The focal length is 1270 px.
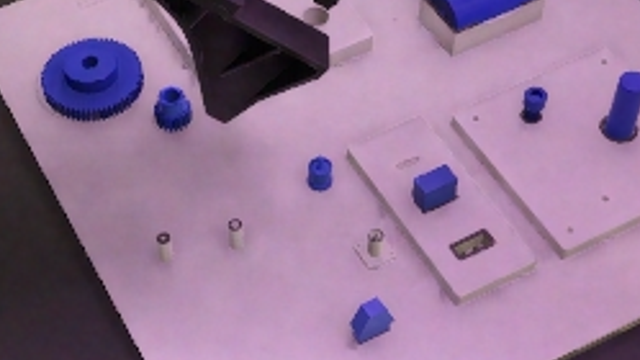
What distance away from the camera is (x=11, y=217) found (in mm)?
720

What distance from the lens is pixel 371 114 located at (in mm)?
760

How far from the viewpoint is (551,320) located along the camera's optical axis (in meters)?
0.68

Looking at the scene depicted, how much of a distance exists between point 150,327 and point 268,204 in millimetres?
102

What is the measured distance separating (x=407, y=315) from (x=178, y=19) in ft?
0.75

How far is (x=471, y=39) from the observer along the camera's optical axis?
78.6cm

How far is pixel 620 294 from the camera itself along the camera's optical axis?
68.6cm

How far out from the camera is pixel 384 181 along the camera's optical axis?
71.9 cm

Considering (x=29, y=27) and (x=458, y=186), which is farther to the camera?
(x=29, y=27)

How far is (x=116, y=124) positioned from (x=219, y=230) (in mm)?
101

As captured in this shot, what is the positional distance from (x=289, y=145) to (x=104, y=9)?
0.17m

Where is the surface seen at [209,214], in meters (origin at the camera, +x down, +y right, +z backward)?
(0.020, -0.062, -0.714)

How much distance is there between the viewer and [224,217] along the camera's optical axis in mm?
713

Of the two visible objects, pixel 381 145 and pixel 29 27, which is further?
pixel 29 27

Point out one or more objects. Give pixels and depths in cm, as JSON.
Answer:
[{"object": "small blue block", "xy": [366, 320], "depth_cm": 64.7}]

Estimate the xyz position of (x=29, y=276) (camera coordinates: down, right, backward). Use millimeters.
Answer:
(54, -162, -695)

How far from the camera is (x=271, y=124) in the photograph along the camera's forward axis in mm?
755
